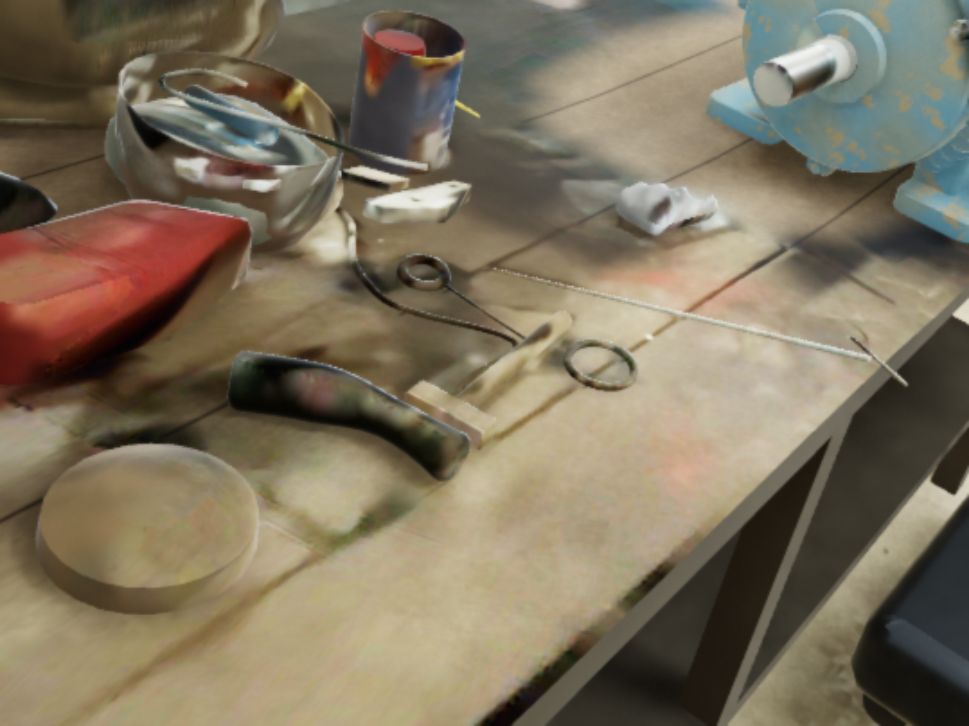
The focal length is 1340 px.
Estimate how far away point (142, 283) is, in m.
0.908
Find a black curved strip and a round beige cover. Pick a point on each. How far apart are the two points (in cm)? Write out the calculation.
Black curved strip: pixel (247, 385), depth ≈ 88.2 cm
Round beige cover: pixel (160, 561), depth ≈ 73.8 cm
Difference in the image plane ≈ 7.8 cm
Depth difference = 88.2 − 73.8 = 14.4 cm
Total distance = √(difference in the image plane² + depth difference²) = √(7.8² + 14.4²) = 16.4 cm
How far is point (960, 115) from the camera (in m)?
1.318
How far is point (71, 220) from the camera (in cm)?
94.6
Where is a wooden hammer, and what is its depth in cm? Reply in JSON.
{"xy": [482, 430], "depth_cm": 91.8}
